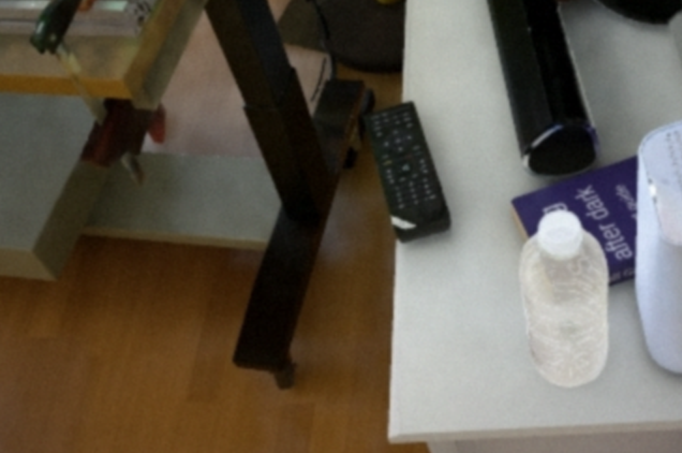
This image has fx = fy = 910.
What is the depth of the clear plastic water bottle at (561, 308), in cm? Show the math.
True size ≈ 6.0 cm
Edges: (524, 312), (606, 305)
Apparent size = √((606 − 524)² + (312 − 305)²) = 82 px
Distance = focal length × true size / apparent size = 910 × 6.0 / 82 = 66.6 cm
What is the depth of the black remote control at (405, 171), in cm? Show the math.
True size ≈ 5.5 cm
Edges: (380, 179), (434, 164)
Apparent size = √((434 − 380)² + (179 − 164)²) = 56 px
Distance = focal length × true size / apparent size = 910 × 5.5 / 56 = 89.4 cm
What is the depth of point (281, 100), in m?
1.347
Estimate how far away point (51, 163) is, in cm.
161.0
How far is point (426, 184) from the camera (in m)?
0.872
